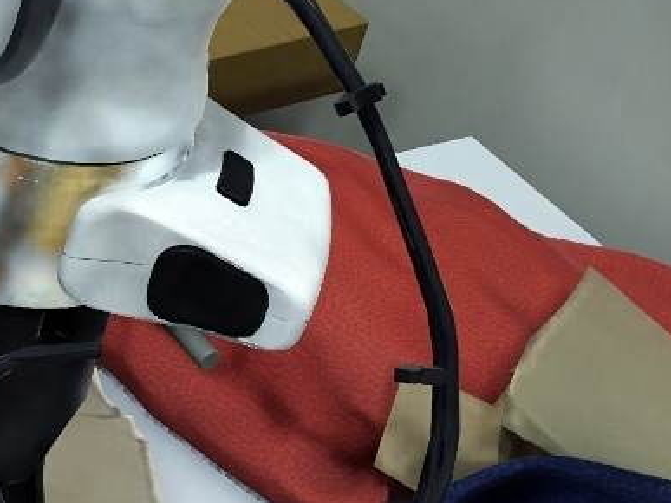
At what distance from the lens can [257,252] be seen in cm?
78.8

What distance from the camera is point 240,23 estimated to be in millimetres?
1533

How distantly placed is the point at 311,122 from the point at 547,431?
0.519 metres

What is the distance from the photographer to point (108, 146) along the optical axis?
0.760m

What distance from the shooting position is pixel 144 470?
1236 millimetres

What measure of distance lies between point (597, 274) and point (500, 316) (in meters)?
0.048

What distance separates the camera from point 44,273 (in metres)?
0.778

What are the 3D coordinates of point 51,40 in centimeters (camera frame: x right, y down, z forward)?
(-6.8, -5.1, 73.7)

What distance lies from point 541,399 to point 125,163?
49.6cm

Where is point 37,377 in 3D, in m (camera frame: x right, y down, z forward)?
(-0.079, 0.033, 0.811)

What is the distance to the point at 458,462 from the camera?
4.071 feet

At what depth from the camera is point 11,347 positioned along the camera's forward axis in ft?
2.625

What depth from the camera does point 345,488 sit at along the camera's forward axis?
1256 mm

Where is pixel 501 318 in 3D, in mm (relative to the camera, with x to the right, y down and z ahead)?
(70, 28, 1294)

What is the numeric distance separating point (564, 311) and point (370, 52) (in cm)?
42.4

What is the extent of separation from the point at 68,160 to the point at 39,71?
0.087ft

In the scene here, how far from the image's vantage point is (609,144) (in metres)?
1.561
